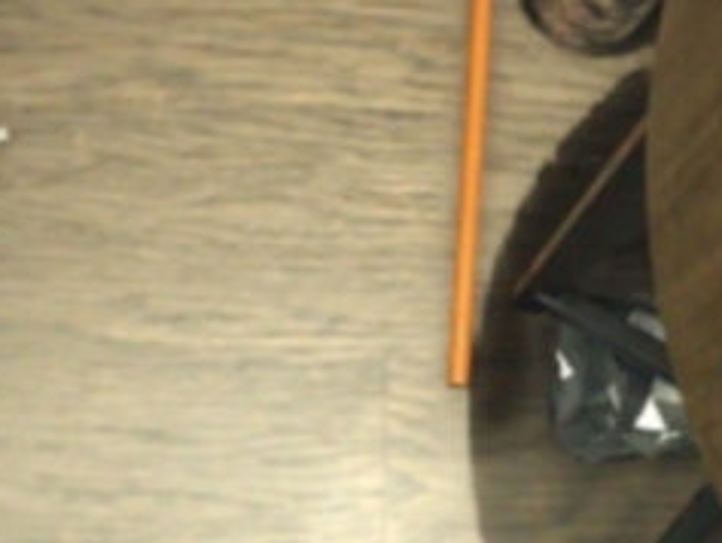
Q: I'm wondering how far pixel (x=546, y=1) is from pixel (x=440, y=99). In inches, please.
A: 2.9
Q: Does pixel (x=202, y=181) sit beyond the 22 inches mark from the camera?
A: yep
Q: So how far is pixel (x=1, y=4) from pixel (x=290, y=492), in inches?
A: 12.0
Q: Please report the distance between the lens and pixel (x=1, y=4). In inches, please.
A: 36.1
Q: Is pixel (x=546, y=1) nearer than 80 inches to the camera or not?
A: yep
